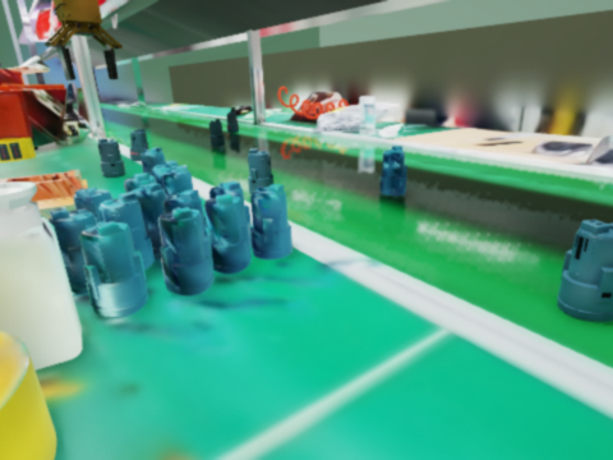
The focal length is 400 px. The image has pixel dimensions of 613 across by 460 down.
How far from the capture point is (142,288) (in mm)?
351

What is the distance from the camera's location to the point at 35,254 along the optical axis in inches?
10.36

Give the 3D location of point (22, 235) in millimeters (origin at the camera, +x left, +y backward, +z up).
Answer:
(178, -260, -4)

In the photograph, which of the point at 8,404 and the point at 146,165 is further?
the point at 146,165

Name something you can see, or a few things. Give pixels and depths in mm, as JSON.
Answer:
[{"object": "blue cylinder", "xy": [588, 276], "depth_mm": 302}, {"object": "white bottle", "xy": [21, 284], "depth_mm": 264}]

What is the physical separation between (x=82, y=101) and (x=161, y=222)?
56.74 inches

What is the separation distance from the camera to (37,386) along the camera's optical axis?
0.213 metres

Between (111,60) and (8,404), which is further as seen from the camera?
(111,60)

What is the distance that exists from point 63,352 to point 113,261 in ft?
0.239

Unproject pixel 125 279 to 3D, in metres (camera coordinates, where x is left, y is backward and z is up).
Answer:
(0.148, -0.336, -0.040)

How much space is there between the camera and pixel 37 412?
0.673ft

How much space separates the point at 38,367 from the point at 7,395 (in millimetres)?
113

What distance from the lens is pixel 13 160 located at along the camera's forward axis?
1.099m

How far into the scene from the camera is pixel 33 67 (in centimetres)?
135.5

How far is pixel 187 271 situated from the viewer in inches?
14.15

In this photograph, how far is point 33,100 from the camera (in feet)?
4.092

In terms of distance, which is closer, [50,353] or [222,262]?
[50,353]

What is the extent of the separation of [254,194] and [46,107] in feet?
4.006
